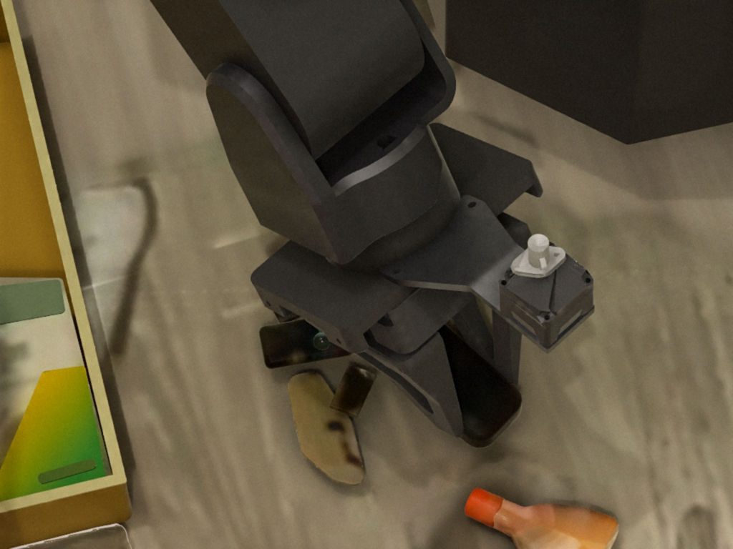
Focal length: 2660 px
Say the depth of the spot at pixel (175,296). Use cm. The distance between the lens and the spot at pixel (175,296) is 112.1 centimetres.
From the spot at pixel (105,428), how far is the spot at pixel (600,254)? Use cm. As the crow flies, the spot at pixel (105,428) to the spot at pixel (600,254) is 22.7 centimetres.
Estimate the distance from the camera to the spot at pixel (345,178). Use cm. In camera coordinates, the spot at pixel (345,178) has a depth of 96.1 centimetres.
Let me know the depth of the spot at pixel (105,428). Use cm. The spot at pixel (105,428) lies at roughly 104.9 centimetres from the camera.
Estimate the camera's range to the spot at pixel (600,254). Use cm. In camera coordinates, the spot at pixel (600,254) has a depth of 112.7 centimetres.
